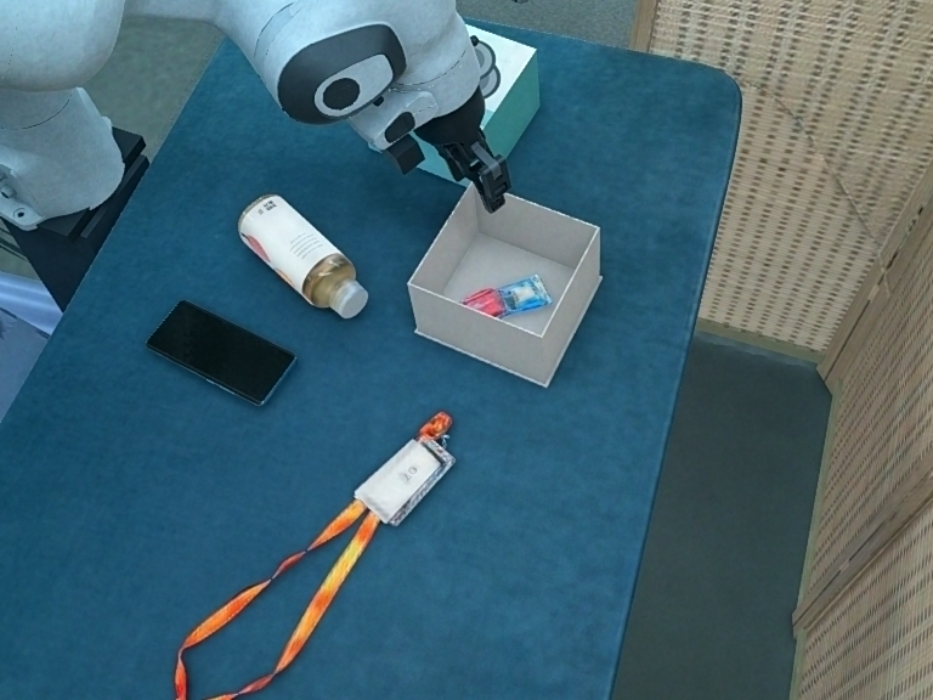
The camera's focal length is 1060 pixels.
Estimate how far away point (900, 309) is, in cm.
159.5
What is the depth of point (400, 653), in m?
1.022
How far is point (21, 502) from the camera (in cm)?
111.1
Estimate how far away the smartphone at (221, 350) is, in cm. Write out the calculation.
Actual size ≈ 7.4 cm
Edges: (207, 380), (234, 324)
Size in pixels = √((234 - 207)² + (380 - 324)²) = 62 px
Distance from the camera = focal length · actual size / size in pixels = 1060 · 7.4 / 62 = 126.5 cm
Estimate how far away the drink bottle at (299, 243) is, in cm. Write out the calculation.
Actual size ≈ 6.6 cm
Edges: (275, 270), (314, 228)
Size in pixels = √((314 - 275)² + (270 - 228)²) = 57 px
Distance from the camera = focal length · actual size / size in pixels = 1060 · 6.6 / 57 = 122.7 cm
